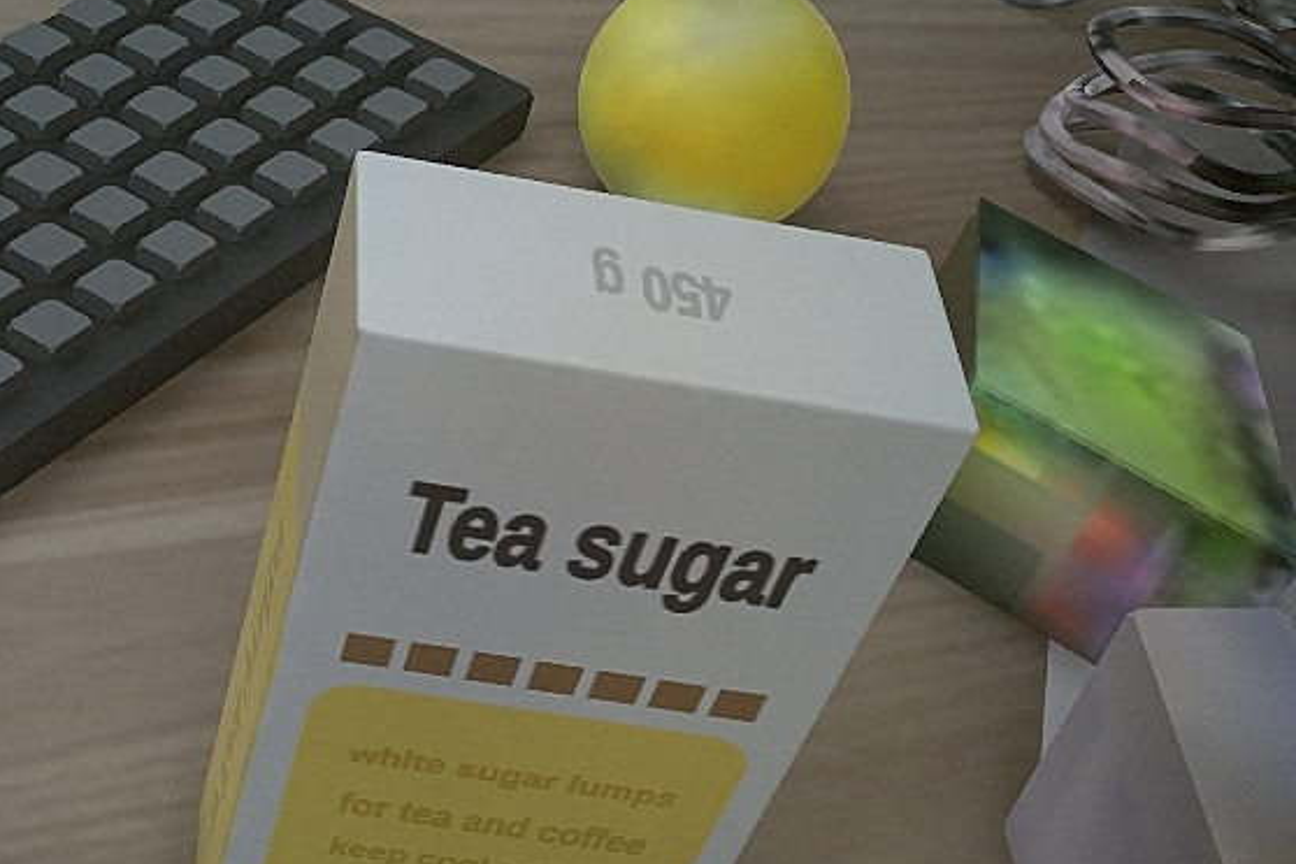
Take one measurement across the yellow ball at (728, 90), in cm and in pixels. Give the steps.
True span ≈ 7.0 cm
Edges: (584, 65), (849, 111)
Span in pixels = √((849 − 584)² + (111 − 65)²) = 269 px
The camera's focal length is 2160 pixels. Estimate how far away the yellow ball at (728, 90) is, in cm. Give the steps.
Distance = focal length × true span ÷ span in pixels = 2160 × 7.0 ÷ 269 = 56.2 cm
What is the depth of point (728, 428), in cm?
29.5
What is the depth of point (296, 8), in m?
0.60
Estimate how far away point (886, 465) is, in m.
0.30
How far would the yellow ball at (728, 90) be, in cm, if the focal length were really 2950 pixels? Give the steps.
Distance = focal length × true span ÷ span in pixels = 2950 × 7.0 ÷ 269 = 76.8 cm
